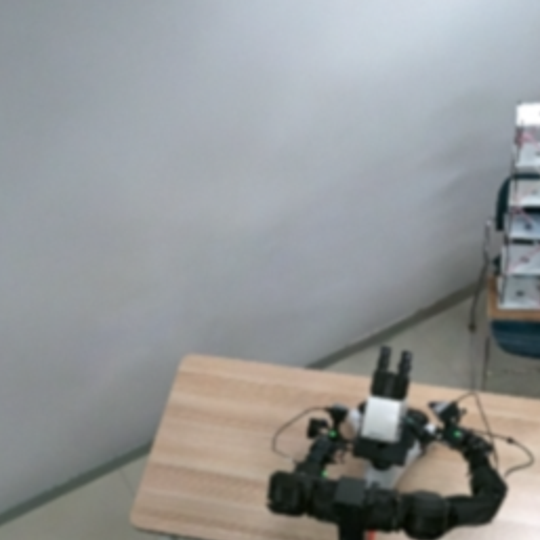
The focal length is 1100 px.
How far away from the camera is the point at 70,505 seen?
3844 millimetres

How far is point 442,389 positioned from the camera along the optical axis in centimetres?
317.4

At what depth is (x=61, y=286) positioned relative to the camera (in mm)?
3200

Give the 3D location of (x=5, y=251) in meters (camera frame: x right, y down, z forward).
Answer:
(-0.726, -0.051, 3.005)

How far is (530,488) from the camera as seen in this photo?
2.939 metres

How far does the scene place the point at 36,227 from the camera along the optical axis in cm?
300.5

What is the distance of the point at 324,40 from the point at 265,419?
107.9 centimetres

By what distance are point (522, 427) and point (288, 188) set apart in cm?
100.5

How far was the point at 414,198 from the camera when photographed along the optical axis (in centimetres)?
373.1

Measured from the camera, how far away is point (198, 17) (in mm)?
2808

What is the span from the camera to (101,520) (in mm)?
3795

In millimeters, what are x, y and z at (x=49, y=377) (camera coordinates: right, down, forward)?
(-696, 339, 3436)

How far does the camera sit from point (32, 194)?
2921 mm

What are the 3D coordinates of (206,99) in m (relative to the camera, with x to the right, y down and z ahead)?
(-0.171, -0.459, 2.999)
